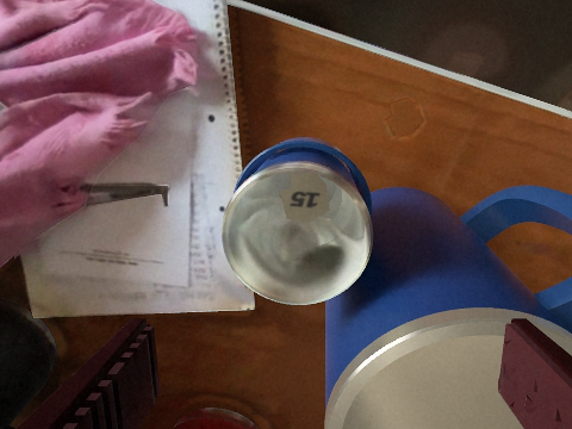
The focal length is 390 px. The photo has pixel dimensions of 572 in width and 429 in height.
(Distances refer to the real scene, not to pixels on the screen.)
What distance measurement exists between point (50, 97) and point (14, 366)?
24.5 cm

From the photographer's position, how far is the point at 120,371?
0.286 feet

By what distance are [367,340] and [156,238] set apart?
26.1cm

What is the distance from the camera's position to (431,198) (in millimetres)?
303

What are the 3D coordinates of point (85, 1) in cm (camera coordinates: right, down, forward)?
(-14.6, -15.5, 29.4)

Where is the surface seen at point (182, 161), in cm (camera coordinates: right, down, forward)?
(-8.9, -4.6, 34.4)

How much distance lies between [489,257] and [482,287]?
4.6 cm

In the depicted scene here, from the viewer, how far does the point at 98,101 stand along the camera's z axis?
0.323 meters

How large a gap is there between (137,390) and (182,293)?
30.3 cm

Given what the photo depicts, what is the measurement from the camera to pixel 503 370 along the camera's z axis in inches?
3.91

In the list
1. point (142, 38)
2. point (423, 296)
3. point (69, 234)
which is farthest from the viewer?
point (69, 234)

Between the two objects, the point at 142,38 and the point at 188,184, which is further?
the point at 188,184

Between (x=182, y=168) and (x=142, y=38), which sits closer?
(x=142, y=38)

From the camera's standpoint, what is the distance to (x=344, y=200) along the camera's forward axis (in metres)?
0.234

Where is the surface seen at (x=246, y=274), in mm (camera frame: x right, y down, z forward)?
(-18, 28, 184)

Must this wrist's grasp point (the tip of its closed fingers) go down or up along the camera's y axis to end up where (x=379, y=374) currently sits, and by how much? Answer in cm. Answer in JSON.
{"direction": "down", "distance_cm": 7.6}

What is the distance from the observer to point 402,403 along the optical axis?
255mm

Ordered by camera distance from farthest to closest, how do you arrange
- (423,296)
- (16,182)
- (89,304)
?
(89,304)
(16,182)
(423,296)

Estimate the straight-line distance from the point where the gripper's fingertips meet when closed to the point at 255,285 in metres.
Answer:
0.083

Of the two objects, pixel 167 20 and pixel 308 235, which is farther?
pixel 167 20

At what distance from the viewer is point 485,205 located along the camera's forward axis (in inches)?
10.57

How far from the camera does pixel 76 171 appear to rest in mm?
346

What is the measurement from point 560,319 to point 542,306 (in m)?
0.012

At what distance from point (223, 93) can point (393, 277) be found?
212 mm

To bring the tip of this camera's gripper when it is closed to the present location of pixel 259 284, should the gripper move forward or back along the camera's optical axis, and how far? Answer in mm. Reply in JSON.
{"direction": "forward", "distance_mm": 81}

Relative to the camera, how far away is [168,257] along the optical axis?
0.378 meters

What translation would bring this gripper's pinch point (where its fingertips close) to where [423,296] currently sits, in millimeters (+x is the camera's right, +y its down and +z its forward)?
(49, -3, 62)
